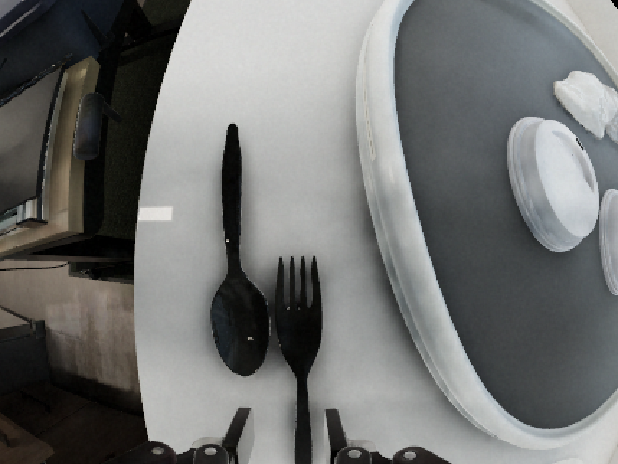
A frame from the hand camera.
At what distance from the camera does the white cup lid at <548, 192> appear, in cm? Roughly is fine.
11cm
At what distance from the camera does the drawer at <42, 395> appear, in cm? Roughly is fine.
66cm
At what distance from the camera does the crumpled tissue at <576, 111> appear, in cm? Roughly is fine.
14cm
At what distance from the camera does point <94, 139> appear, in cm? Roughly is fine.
27cm
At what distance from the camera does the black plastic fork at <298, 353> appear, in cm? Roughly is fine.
13cm
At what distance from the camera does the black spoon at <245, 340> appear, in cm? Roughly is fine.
13cm
